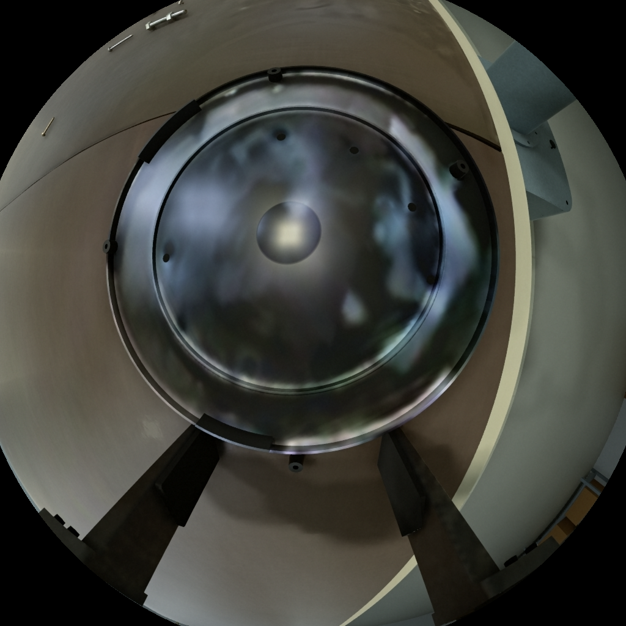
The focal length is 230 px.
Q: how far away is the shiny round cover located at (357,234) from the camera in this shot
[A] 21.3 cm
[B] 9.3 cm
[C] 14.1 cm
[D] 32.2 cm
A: [B] 9.3 cm
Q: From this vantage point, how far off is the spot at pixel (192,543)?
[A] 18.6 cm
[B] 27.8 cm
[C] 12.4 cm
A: [C] 12.4 cm
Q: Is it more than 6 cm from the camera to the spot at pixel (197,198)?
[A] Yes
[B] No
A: [A] Yes
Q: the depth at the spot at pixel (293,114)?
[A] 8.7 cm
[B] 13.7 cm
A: [A] 8.7 cm
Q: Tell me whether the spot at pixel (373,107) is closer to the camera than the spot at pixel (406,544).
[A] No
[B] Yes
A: [B] Yes
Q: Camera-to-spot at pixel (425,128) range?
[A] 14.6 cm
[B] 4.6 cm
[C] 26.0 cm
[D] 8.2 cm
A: [D] 8.2 cm
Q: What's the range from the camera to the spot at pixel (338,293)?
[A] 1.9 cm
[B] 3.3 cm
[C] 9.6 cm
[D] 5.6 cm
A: [C] 9.6 cm
